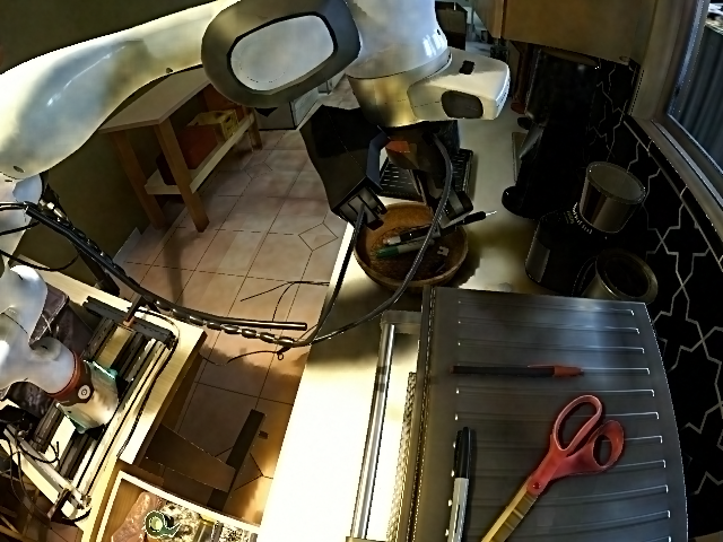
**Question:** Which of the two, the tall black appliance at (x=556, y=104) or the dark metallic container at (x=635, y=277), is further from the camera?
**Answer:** the tall black appliance

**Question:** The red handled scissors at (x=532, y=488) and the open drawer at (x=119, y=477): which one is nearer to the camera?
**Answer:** the red handled scissors

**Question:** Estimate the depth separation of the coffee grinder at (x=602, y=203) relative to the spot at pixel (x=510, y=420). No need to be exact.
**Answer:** 23 cm

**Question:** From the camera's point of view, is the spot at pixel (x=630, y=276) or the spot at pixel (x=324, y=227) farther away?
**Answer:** the spot at pixel (x=324, y=227)

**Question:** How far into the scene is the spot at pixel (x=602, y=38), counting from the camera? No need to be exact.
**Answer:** 56 cm

